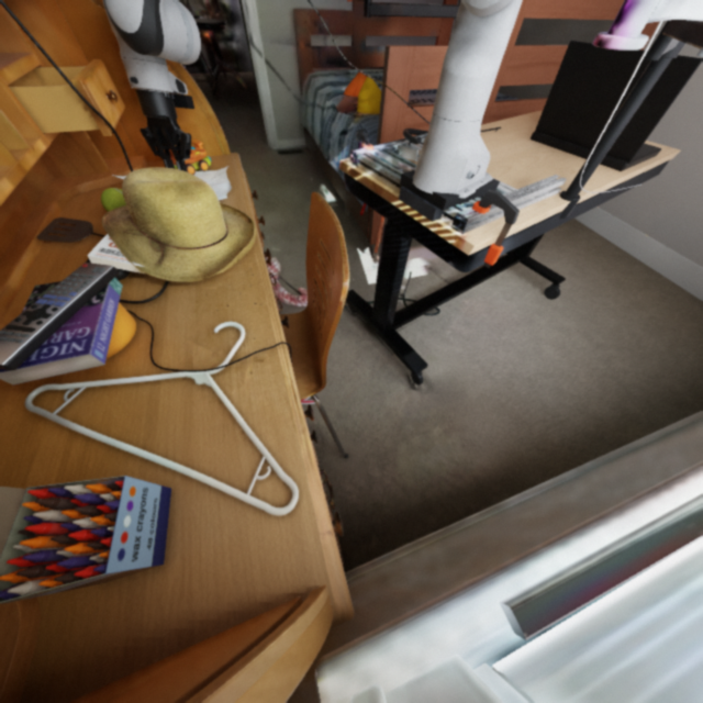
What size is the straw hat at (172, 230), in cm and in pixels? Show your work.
Actual size: about 21.6 cm
Edge pixels: (141, 271), (209, 185)
Apparent size = sqrt((209 - 141)^2 + (271 - 185)^2) = 110 px
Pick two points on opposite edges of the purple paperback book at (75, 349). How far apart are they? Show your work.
Actual size: about 7.0 cm
Edge pixels: (59, 329), (90, 367)
Apparent size = sqrt((90 - 59)^2 + (367 - 329)^2) = 49 px
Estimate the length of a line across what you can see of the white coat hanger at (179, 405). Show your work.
Actual size: about 12.9 cm
Edge pixels: (155, 463), (194, 372)
Apparent size = sqrt((194 - 155)^2 + (463 - 372)^2) = 99 px
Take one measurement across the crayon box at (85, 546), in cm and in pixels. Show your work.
Actual size: about 8.8 cm
Edge pixels: (79, 481), (89, 586)
Apparent size = sqrt((89 - 79)^2 + (586 - 481)^2) = 105 px
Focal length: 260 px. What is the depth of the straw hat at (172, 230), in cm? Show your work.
Depth = focal length * actual size / apparent size = 260 * 21.6 / 110 = 51.1 cm
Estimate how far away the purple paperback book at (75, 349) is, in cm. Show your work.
Depth = focal length * actual size / apparent size = 260 * 7.0 / 49 = 37.1 cm
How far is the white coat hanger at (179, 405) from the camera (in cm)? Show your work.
Depth = focal length * actual size / apparent size = 260 * 12.9 / 99 = 33.9 cm
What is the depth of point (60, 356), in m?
0.33
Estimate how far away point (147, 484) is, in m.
0.27
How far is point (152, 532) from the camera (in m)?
0.27
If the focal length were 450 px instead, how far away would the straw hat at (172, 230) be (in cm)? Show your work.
Depth = focal length * actual size / apparent size = 450 * 21.6 / 110 = 88.4 cm
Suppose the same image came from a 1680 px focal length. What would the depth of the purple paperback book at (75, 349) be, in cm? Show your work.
Depth = focal length * actual size / apparent size = 1680 * 7.0 / 49 = 240.0 cm
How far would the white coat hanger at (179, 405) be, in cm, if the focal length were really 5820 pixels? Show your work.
Depth = focal length * actual size / apparent size = 5820 * 12.9 / 99 = 758.4 cm
